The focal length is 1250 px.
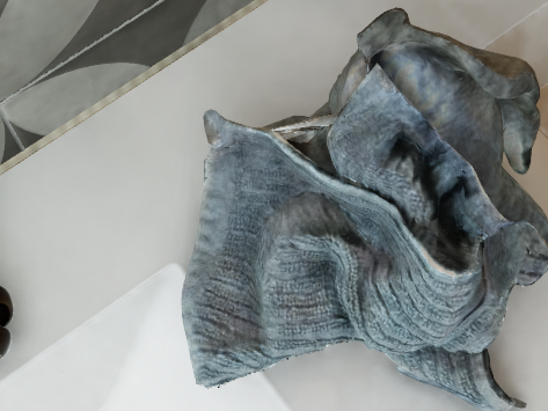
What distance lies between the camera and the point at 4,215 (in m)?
0.80

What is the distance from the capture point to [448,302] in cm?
63.8

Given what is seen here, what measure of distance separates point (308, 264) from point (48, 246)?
183 mm

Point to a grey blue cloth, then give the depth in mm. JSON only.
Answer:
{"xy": [351, 243], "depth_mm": 697}

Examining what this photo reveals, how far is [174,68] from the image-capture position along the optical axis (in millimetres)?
838

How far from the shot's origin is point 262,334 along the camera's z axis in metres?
0.71

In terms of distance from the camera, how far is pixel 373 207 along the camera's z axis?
2.258 ft

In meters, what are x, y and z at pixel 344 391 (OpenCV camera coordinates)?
(0.042, 0.111, 0.739)

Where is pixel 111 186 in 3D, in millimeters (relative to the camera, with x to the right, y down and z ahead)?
(-104, -12, 806)

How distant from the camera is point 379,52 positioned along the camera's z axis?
0.70 meters

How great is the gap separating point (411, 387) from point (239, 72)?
0.24 meters

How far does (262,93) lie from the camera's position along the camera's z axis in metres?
0.82

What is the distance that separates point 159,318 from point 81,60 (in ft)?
0.56

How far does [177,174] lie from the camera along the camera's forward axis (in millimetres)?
806

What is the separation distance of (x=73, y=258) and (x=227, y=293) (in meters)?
0.11
